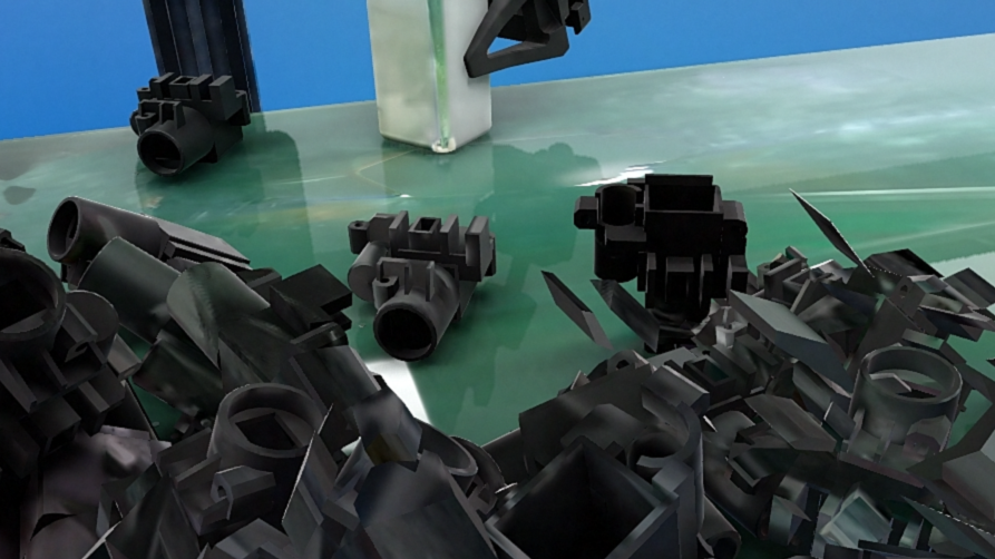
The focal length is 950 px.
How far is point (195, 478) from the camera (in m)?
0.215
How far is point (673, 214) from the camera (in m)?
0.349
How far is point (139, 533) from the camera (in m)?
0.209
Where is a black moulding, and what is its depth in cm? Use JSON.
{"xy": [429, 264], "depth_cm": 37.3}
